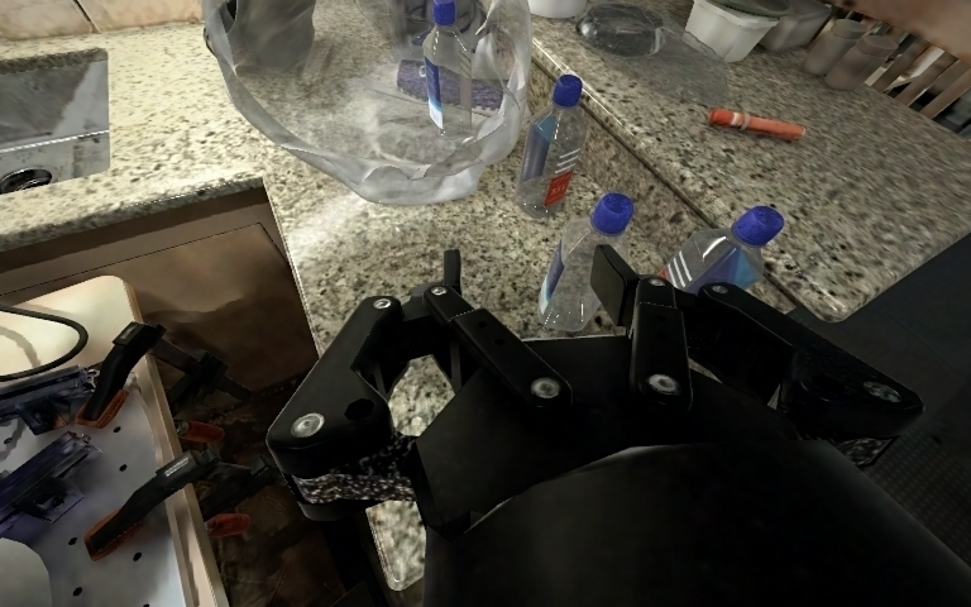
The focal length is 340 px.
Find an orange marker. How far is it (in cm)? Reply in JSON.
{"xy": [771, 129], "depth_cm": 45.7}
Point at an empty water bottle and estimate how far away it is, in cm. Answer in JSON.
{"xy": [555, 138], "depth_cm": 40.3}
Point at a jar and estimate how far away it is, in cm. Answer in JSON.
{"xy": [837, 79], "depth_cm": 54.5}
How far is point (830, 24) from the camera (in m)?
0.69
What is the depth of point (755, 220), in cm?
28.7
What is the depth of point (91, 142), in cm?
74.0
